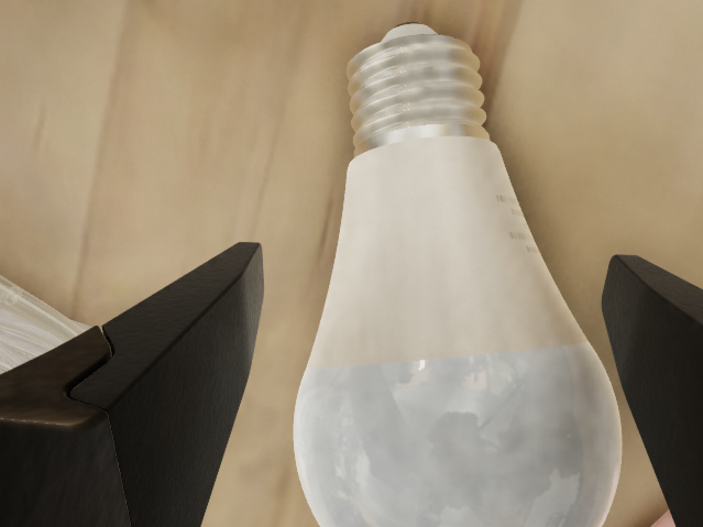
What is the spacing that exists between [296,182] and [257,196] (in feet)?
0.035

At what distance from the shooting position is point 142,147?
6.70 inches

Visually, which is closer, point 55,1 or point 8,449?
point 8,449

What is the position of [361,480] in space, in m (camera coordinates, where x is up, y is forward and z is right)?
(-0.033, 0.104, 0.002)

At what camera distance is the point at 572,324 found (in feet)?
0.382

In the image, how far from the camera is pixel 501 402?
10.0cm

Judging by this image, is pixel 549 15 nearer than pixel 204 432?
No

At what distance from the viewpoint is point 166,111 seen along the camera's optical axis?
16.7cm

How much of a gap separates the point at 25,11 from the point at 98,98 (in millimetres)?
30

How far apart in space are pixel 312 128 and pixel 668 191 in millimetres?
78

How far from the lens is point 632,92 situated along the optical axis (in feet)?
0.452

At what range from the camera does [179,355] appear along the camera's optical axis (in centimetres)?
7.5

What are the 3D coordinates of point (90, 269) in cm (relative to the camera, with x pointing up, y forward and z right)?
(-0.1, 18.0, -6.9)

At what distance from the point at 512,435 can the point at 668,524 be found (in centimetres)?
6.9

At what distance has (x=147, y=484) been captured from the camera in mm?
70

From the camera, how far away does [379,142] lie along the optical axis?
124 millimetres
